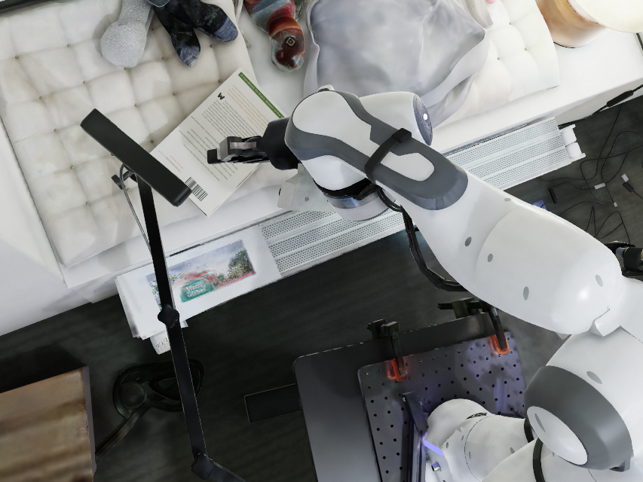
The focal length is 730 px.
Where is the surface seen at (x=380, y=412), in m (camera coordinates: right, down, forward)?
(0.103, 0.301, 1.281)

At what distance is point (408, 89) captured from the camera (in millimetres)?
1303

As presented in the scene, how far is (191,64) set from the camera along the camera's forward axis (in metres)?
1.221

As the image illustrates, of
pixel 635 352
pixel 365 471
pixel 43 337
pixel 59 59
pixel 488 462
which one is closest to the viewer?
pixel 635 352

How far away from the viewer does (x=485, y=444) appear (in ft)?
3.571

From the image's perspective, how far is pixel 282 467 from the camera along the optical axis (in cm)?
197.6

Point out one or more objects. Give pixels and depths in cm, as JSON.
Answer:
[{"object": "black blue socks", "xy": [182, 35], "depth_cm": 121.1}, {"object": "grey speckled socks", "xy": [118, 46], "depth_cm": 115.8}]

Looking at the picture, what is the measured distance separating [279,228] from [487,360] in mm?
488

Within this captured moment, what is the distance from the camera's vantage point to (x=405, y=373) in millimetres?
1287

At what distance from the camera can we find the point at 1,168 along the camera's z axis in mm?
893

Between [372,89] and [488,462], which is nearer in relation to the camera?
[488,462]

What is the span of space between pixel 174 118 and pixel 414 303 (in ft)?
3.670

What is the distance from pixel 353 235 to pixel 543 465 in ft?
2.428

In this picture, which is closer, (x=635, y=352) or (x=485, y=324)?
(x=635, y=352)

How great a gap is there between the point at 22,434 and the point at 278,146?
3.570 ft

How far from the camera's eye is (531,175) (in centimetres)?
165.6

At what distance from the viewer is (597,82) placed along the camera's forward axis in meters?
1.489

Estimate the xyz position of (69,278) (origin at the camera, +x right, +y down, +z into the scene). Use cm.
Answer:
(-41.6, 6.2, 119.8)
